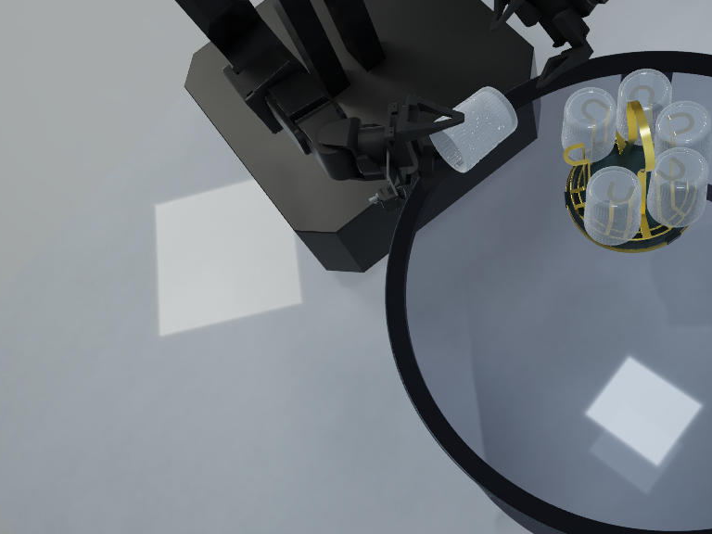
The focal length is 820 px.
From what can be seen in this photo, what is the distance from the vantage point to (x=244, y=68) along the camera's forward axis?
4.326ft

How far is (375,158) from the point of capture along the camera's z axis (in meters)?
1.098

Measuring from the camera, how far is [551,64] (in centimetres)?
114.6

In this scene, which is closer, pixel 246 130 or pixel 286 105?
pixel 286 105

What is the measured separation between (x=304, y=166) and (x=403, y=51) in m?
0.324

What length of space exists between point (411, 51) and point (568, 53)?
0.634 meters

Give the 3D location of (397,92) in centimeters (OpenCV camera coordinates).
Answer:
(8.5, -36.0, 168.3)

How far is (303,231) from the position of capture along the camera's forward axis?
1.619 meters

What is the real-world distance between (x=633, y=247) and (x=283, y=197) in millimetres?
726

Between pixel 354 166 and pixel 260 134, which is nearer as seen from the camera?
pixel 354 166

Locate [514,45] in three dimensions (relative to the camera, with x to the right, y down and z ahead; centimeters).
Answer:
(31.9, -44.7, 164.8)

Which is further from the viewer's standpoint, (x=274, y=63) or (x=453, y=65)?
(x=453, y=65)

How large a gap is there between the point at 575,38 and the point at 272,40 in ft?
1.585

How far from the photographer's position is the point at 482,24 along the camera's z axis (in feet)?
5.539

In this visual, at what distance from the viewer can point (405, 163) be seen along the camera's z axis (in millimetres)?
1089

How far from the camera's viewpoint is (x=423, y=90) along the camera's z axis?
1.667 meters

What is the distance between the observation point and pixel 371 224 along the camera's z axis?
5.415 ft

